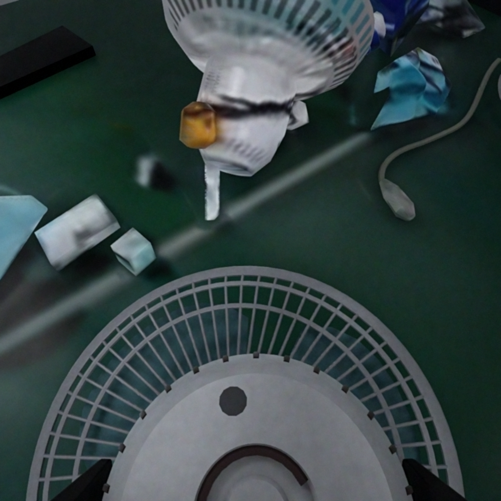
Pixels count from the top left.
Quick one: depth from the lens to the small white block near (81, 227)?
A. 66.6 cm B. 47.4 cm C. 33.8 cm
C
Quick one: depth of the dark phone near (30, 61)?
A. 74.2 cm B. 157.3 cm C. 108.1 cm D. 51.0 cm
D
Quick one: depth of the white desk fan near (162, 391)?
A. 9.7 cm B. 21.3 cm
B
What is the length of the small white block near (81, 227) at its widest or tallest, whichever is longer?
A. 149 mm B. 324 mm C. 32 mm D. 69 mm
D
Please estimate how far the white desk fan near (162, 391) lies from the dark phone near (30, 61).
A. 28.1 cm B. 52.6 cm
B
